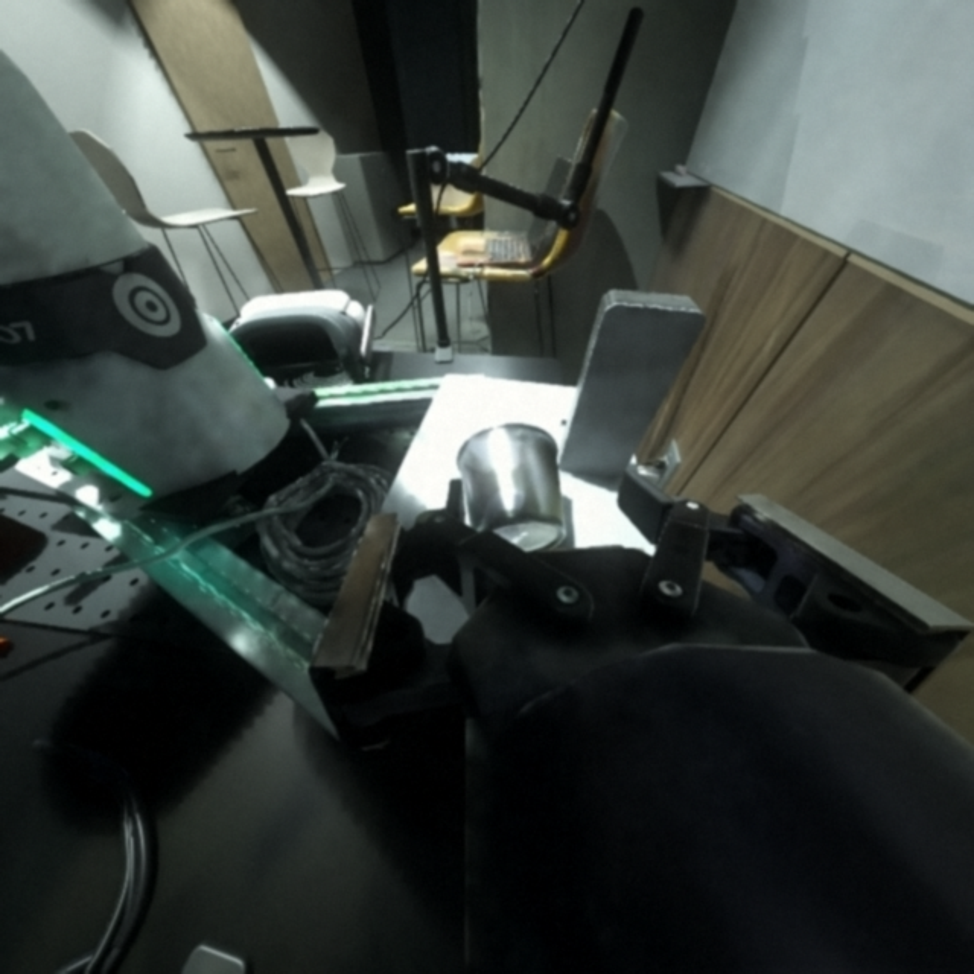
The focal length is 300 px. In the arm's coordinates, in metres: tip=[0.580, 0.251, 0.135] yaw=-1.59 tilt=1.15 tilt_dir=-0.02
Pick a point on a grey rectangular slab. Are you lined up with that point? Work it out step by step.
Grey rectangular slab: at (606, 397)
Where the gripper would land if lowered vertically: (529, 528)
Error right in the picture ≈ 0.053 m
Error up in the picture ≈ 0.054 m
Picture right, in the arm's axes = (cos(yaw), sin(yaw)) = (cos(-1.59), sin(-1.59)) = (-0.019, -1.000)
Picture up, in the arm's axes = (-sin(yaw), cos(yaw)) = (1.000, -0.019)
Move = error right × picture right + error up × picture up = 0.053 × (-0.019, -1.000) + 0.054 × (1.000, -0.019) = (0.053, -0.054) m
Target = tip + move = (0.580, 0.251) + (0.053, -0.054) = (0.633, 0.197) m
Length of the move = √(0.053² + (-0.054)²) = 0.076 m
Lined up (within 0.02 m)? 0.076 ≥ 0.02, so no
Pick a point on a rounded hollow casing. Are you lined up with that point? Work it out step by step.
Rounded hollow casing: at (326, 315)
Where the gripper would land if lowered vertically: (529, 528)
Error right in the picture ≈ -0.231 m
Error up in the picture ≈ 0.338 m
Picture right, in the arm's axes = (cos(yaw), sin(yaw)) = (cos(-1.59), sin(-1.59)) = (-0.019, -1.000)
Picture up, in the arm's axes = (-sin(yaw), cos(yaw)) = (1.000, -0.019)
Move = error right × picture right + error up × picture up = -0.231 × (-0.019, -1.000) + 0.338 × (1.000, -0.019) = (0.342, 0.225) m
Target = tip + move = (0.580, 0.251) + (0.342, 0.225) = (0.922, 0.476) m
Length of the move = √(0.342² + 0.225²) = 0.409 m
Lined up (within 0.02 m)? 0.409 ≥ 0.02, so no
